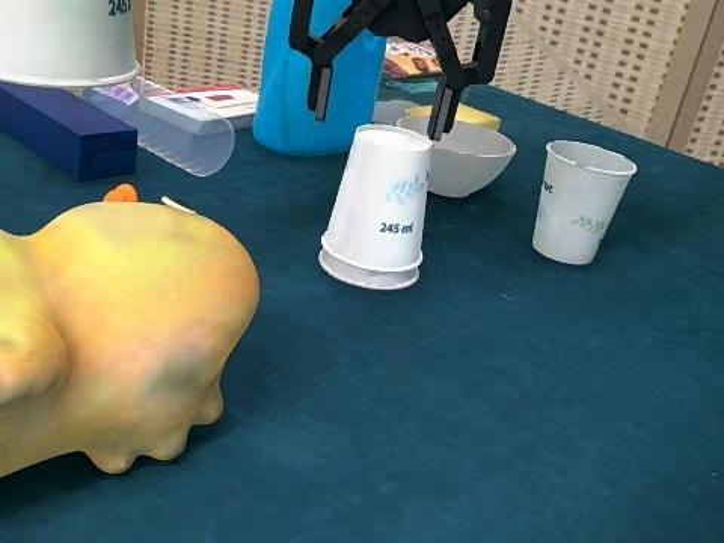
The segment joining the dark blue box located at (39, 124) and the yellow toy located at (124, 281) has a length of 403 millimetres.
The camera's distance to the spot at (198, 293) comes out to 343 millimetres.
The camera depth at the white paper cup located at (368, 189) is 555 millimetres.
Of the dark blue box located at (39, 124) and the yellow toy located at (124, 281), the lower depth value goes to the yellow toy.
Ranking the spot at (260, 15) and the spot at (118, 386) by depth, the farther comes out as the spot at (260, 15).
